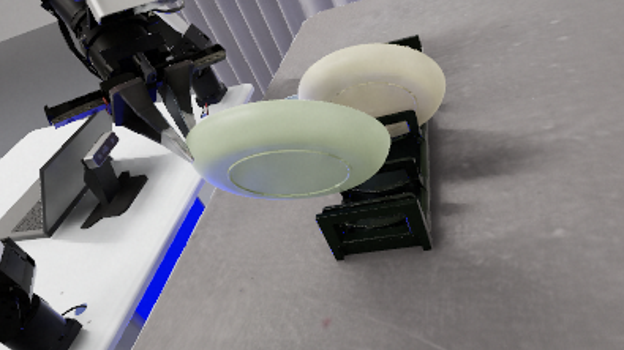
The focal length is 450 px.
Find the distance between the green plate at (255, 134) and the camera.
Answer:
14.1 inches
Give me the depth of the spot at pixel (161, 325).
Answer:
22.8 inches
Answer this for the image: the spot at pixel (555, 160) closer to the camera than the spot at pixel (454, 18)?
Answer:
Yes
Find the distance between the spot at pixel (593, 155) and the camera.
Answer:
20.3 inches
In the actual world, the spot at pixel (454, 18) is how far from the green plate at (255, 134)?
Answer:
28.0 inches
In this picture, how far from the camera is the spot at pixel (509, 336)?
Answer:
15.9 inches
